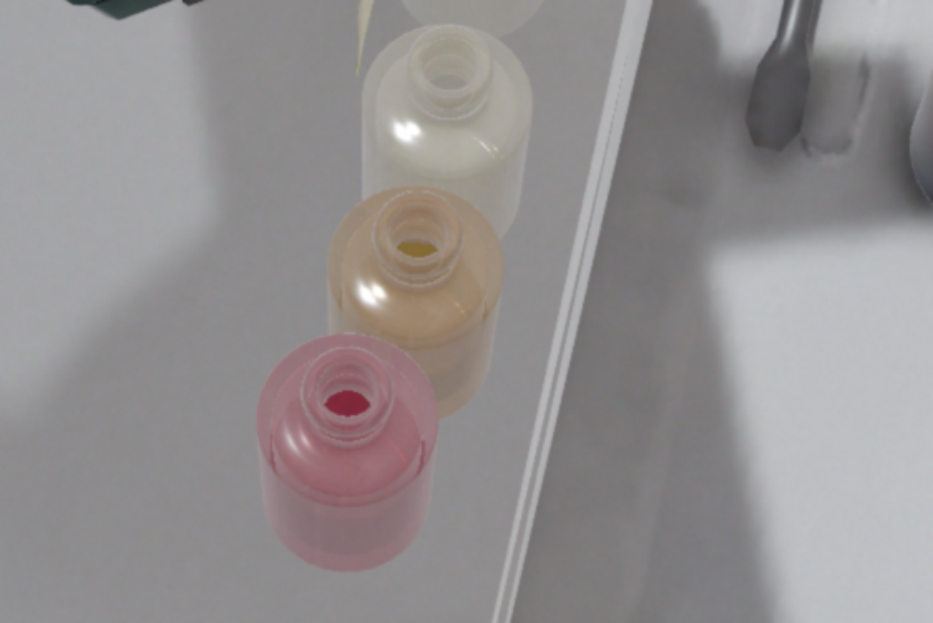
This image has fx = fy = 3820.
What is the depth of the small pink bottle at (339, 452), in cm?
53.7
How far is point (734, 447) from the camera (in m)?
0.571
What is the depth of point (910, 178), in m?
0.587
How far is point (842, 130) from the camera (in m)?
0.590
